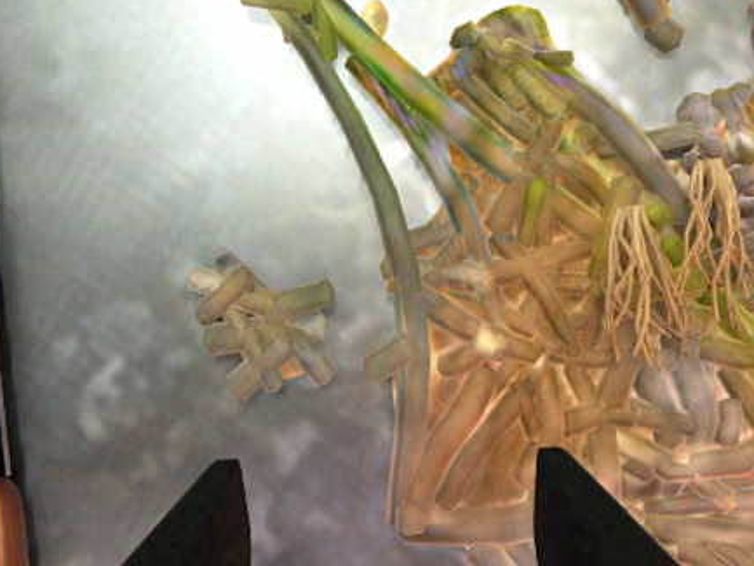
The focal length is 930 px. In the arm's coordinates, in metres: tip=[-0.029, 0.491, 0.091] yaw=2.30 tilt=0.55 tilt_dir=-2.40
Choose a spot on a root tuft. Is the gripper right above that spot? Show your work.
Root tuft: pixel (728, 215)
Where the gripper would land: (391, 420)
Error right in the image ≈ 0.055 m
Error up in the image ≈ 0.034 m
Image right, in the arm's axes = (cos(yaw), sin(yaw)) = (cos(2.30), sin(2.30)) = (-0.666, 0.746)
Image up, in the arm's axes = (-sin(yaw), cos(yaw)) = (-0.746, -0.666)
Move = error right × image right + error up × image up = 0.055 × (-0.666, 0.746) + 0.034 × (-0.746, -0.666) = (-0.062, 0.018) m
Goal = tip + move = (-0.029, 0.491) + (-0.062, 0.018) = (-0.091, 0.509) m
Distance to move = √((-0.062)² + 0.018²) = 0.065 m
Lined up (within 0.02 m)? 0.065 ≥ 0.02, so no
